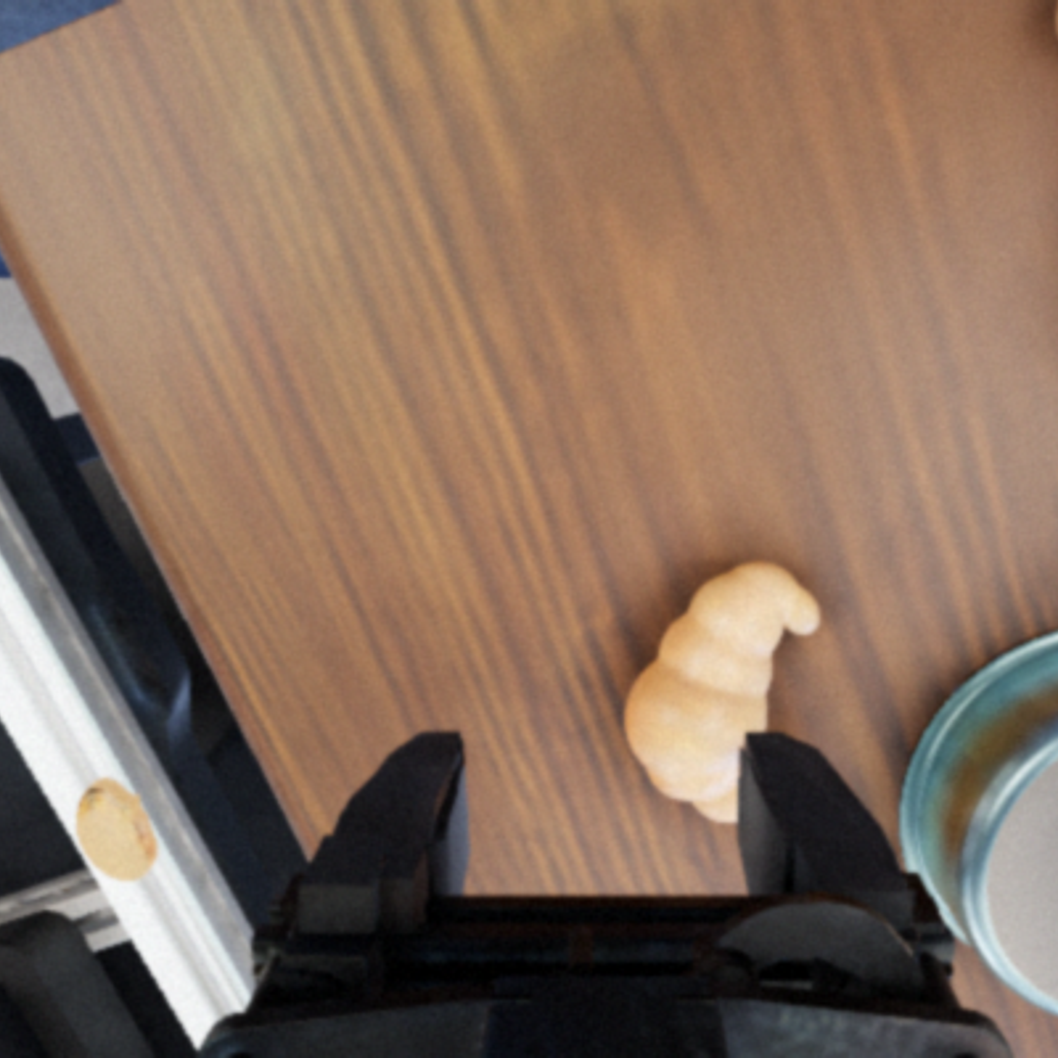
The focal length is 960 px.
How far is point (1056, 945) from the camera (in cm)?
22.1
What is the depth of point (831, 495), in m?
0.23
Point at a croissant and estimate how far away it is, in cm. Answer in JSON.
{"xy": [707, 731], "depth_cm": 21.1}
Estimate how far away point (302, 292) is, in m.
0.21
